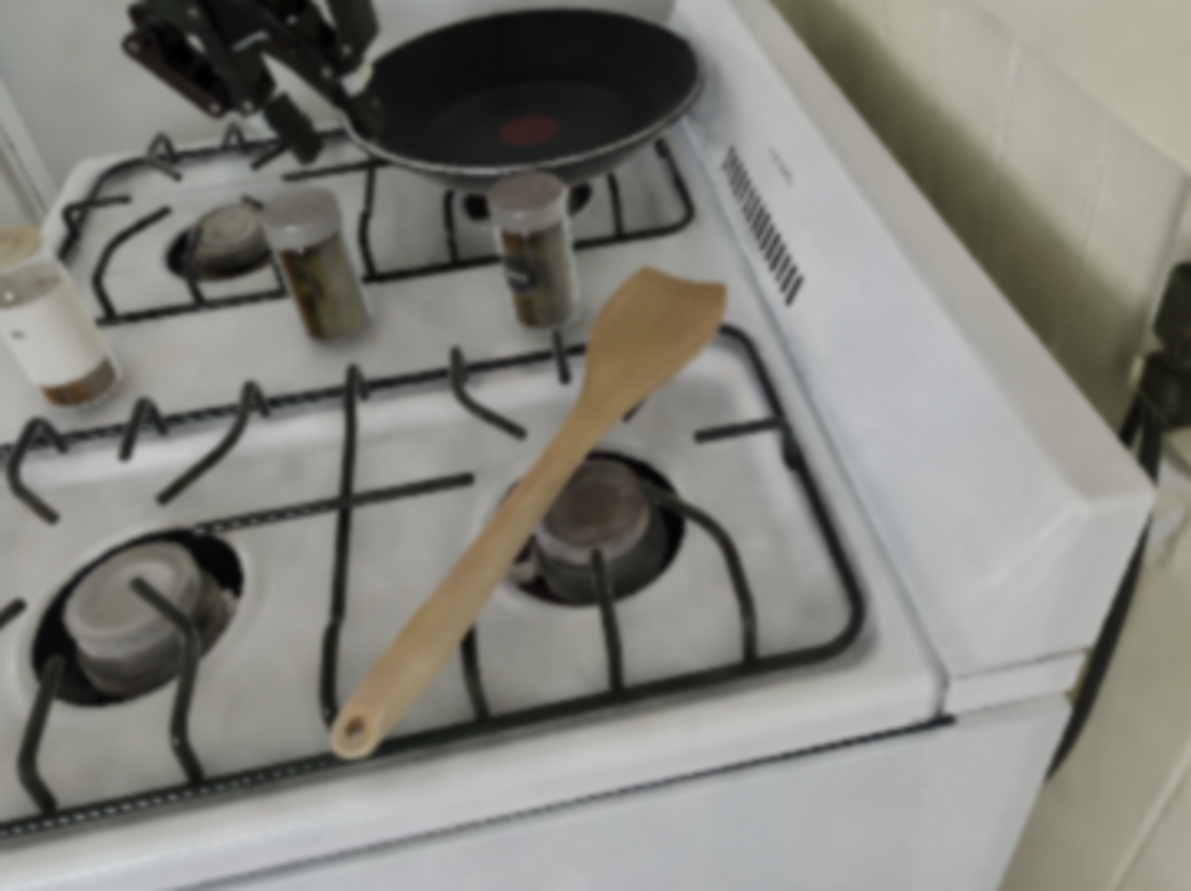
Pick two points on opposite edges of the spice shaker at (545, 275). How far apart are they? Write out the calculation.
Actual span ≈ 4.3 cm
Edge pixels: (503, 281), (575, 272)
Span in pixels = √((575 - 503)² + (281 - 272)²) = 73 px
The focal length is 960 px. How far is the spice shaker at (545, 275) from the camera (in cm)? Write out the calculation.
Depth = focal length · actual span / span in pixels = 960 · 4.3 / 73 = 56.5 cm
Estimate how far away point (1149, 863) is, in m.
0.514
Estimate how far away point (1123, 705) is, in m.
0.511
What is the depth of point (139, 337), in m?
0.617
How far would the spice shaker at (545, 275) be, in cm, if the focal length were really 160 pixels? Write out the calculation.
Depth = focal length · actual span / span in pixels = 160 · 4.3 / 73 = 9.4 cm
